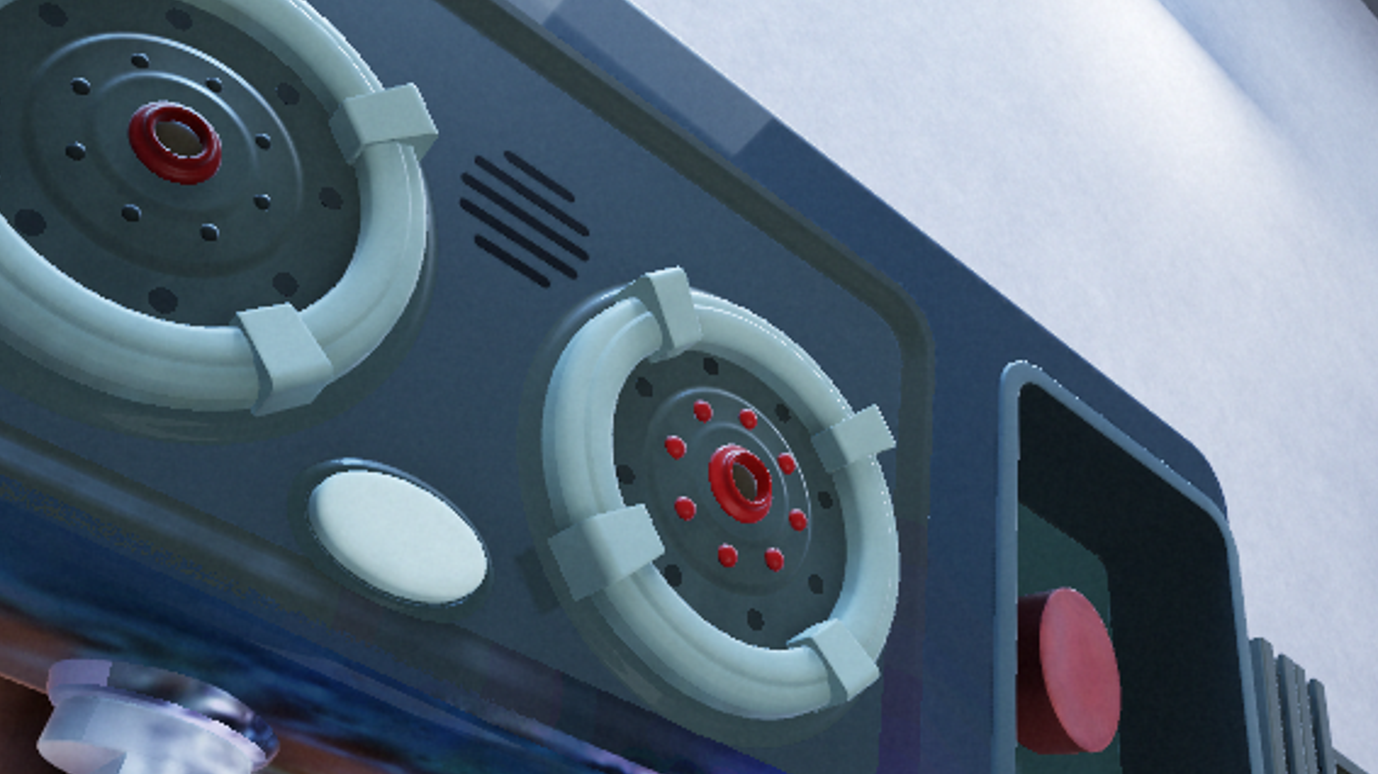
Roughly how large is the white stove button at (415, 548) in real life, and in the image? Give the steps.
Actual size ≈ 2.8 cm
Endpoints: (319, 485), (474, 588)
Apparent size = sqrt((474 - 319)^2 + (588 - 485)^2) = 186 px
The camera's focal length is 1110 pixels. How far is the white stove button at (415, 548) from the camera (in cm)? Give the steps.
Depth = focal length * actual size / apparent size = 1110 * 2.8 / 186 = 16.7 cm
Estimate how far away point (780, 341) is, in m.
0.224
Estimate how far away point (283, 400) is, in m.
0.159
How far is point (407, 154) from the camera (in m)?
0.186
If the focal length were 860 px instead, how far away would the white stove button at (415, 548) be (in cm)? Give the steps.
Depth = focal length * actual size / apparent size = 860 * 2.8 / 186 = 12.9 cm
